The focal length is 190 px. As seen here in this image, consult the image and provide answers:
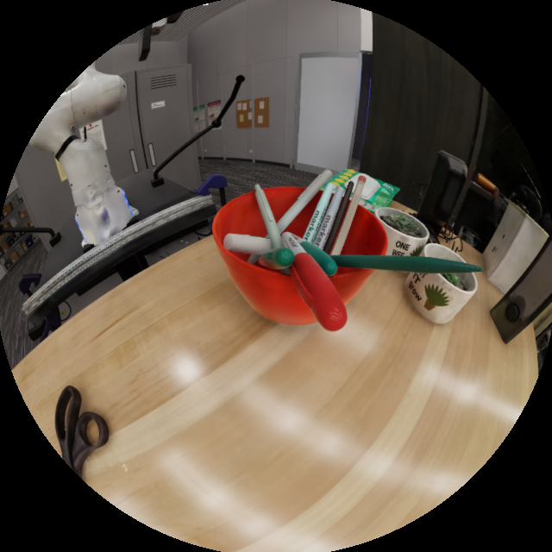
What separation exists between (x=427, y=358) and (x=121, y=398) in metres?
0.285

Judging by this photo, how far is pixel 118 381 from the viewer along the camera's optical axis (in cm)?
11.6

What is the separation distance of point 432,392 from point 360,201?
1.099 ft

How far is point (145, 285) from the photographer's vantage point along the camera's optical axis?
200 mm

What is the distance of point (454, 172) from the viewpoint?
0.170m

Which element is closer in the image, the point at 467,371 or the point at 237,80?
the point at 467,371

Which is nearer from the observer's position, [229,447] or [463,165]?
[229,447]

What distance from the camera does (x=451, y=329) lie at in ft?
0.506

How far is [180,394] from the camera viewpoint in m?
0.120

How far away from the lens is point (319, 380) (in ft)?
0.438

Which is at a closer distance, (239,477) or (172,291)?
(239,477)

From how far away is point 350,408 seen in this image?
4.54 inches

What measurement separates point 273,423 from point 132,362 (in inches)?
5.34

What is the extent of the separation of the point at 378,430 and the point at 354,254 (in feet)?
0.541

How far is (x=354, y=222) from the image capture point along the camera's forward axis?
0.593 feet

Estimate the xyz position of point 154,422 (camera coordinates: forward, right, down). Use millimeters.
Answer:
(99, -95, 114)

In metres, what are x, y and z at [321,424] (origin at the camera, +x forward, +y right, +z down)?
(0.108, 0.033, 0.107)
